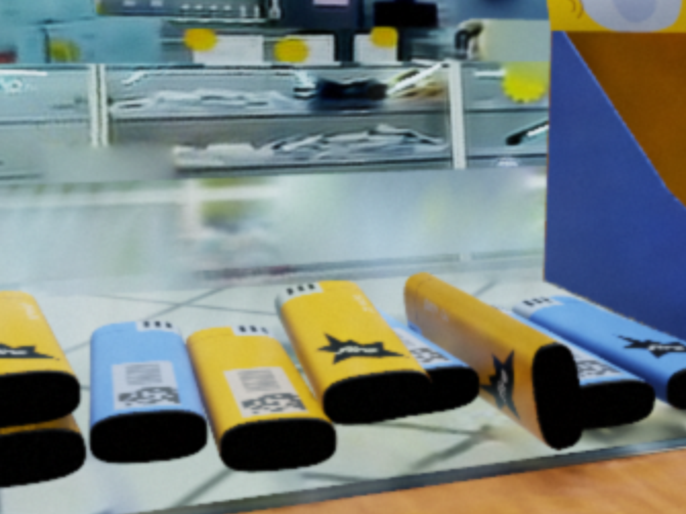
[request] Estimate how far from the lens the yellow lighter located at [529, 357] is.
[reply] 24.6 centimeters.
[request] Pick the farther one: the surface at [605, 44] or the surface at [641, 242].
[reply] The surface at [605, 44].
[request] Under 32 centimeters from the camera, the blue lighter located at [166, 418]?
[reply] Yes.
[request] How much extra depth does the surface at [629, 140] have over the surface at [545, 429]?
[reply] 10.5 centimeters.
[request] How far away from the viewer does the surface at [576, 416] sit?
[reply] 24.8 centimeters.
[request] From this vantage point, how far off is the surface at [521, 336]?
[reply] 25.3 centimeters.
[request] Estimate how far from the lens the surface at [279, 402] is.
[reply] 24.8 centimeters.
